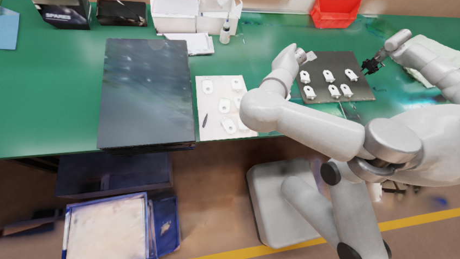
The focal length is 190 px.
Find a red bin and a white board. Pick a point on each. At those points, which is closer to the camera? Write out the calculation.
Red bin: pixel (322, 13), depth ≈ 137.1 cm
White board: pixel (210, 102), depth ≈ 98.6 cm
Comparison: 98.6 < 137.1
Answer: white board
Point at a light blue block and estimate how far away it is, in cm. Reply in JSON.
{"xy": [6, 33], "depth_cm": 96.0}
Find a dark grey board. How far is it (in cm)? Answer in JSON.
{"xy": [365, 93], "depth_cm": 116.0}
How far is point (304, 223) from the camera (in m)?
1.288
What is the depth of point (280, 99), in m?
0.487
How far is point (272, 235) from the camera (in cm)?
123.3
